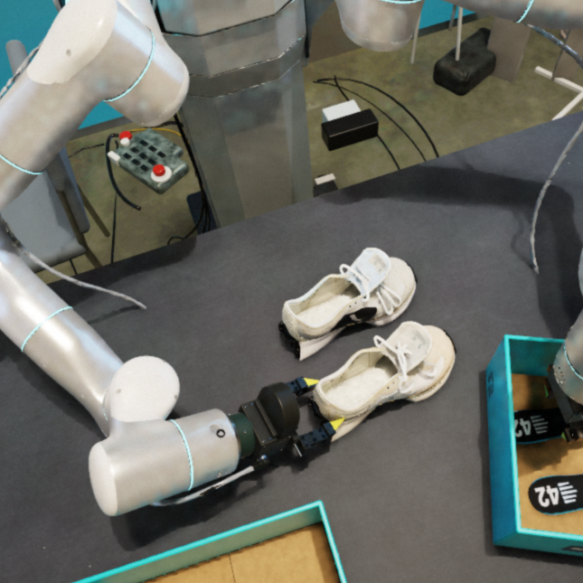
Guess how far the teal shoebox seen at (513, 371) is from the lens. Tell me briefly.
981mm, roughly.
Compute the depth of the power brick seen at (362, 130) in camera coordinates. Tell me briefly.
Close to 2430mm.
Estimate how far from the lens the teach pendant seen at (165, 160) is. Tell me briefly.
Looks like 2452mm.
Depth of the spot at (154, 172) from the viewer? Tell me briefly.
Around 2371mm.
